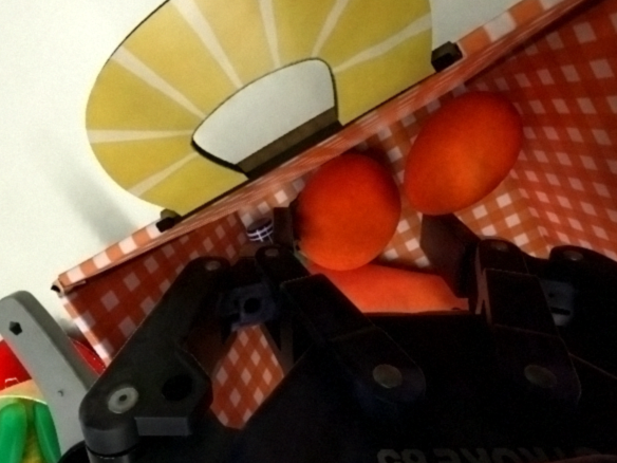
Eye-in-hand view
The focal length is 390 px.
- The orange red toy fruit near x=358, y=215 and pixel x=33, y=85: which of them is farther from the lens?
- pixel x=33, y=85
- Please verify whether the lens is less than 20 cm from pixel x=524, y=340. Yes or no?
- yes
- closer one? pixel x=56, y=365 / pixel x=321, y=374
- pixel x=321, y=374
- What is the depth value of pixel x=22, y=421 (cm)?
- about 22.2 cm
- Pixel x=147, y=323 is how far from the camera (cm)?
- about 9.1 cm
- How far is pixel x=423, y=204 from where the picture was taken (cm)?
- about 14.0 cm
